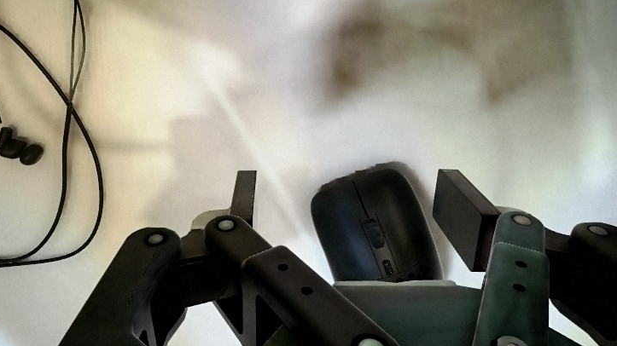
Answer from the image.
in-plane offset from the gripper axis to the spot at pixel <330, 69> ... right: 0.2 centimetres, then up: 3.4 centimetres
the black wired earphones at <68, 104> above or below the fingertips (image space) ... above
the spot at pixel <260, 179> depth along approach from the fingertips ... 6.8 centimetres
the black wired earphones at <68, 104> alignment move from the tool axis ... left: 13.2 centimetres, then up: 2.0 centimetres
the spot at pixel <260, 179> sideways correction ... left: 3.7 centimetres
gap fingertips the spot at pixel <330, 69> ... 7.5 centimetres
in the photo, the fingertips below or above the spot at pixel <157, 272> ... above
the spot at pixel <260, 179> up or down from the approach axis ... down
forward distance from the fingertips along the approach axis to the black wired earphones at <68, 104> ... 5.6 centimetres
